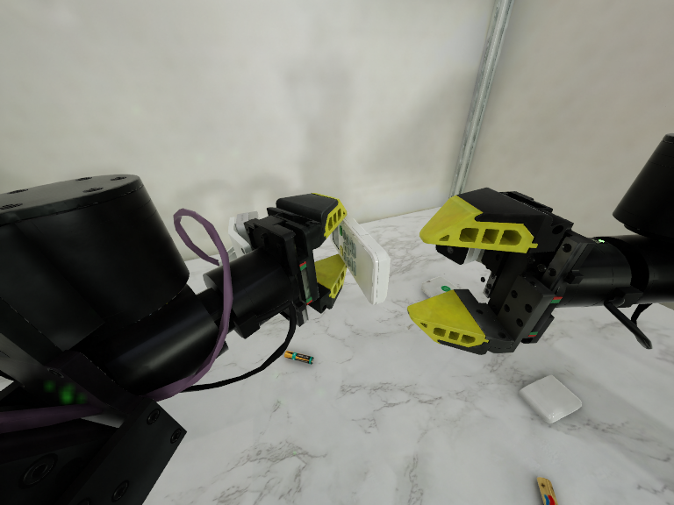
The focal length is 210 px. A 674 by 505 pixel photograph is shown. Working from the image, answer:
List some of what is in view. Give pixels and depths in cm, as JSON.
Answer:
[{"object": "white remote control", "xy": [364, 277], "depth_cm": 19.0}]

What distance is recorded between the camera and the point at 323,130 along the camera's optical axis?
21.55 inches

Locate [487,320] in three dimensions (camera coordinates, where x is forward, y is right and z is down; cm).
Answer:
(19.4, 13.6, 6.1)

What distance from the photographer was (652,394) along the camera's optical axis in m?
0.26

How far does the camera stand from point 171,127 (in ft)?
1.47

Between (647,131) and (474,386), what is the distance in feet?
1.83

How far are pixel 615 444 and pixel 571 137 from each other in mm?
576

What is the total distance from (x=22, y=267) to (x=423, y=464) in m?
0.32

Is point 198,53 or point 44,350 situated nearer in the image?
point 44,350

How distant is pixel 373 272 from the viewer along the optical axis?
0.552ft

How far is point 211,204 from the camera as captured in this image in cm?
54.6

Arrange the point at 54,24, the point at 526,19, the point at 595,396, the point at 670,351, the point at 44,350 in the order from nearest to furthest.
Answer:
the point at 44,350 < the point at 595,396 < the point at 670,351 < the point at 54,24 < the point at 526,19

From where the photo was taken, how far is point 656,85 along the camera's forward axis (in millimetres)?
369

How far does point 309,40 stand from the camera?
0.45 meters

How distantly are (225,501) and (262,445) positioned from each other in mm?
46

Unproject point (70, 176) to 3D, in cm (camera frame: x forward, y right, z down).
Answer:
(43.5, -53.9, -15.4)

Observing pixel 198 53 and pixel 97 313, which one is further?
pixel 198 53

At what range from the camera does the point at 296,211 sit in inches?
7.30
